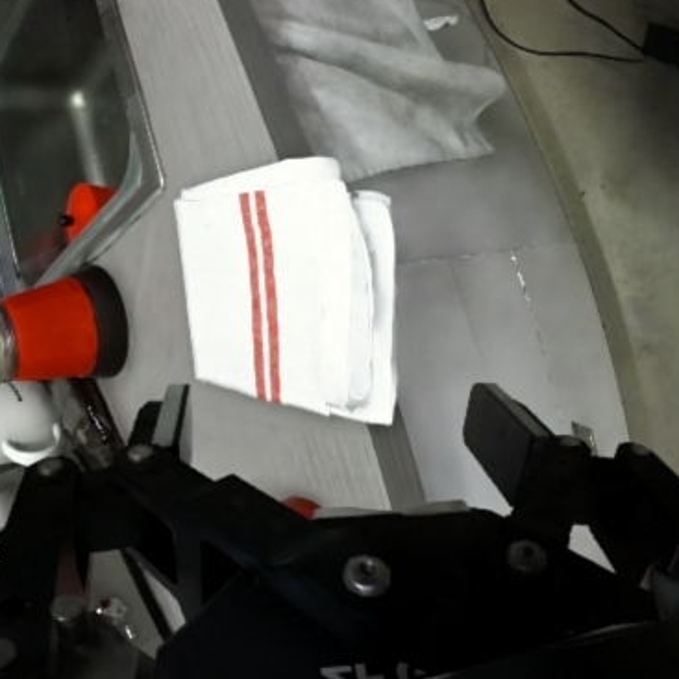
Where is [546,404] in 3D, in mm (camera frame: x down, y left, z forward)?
(78, -262, 650)

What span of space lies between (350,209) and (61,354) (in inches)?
11.93

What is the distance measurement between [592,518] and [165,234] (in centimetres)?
38.4

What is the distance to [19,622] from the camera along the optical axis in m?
0.06

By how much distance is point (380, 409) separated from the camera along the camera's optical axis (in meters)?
0.32

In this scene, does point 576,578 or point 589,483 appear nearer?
point 576,578

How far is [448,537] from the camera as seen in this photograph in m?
0.09

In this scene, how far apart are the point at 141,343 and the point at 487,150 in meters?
0.51

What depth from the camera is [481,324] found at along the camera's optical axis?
1.826 ft

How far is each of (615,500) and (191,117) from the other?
373 millimetres

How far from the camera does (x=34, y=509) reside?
84mm

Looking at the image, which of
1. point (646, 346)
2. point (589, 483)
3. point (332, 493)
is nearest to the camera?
point (589, 483)

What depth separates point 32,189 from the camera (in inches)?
27.50

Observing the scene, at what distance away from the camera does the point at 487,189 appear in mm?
686

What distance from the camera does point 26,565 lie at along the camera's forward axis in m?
0.07

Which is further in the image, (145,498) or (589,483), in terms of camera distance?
(589,483)

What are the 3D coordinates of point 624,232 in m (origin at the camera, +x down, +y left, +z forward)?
(-0.219, -0.591, 1.009)

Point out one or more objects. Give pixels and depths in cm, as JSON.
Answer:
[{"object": "kitchen cabinetry", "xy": [559, 302], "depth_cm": 78.9}, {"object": "white towel", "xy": [309, 341], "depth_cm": 33.7}]
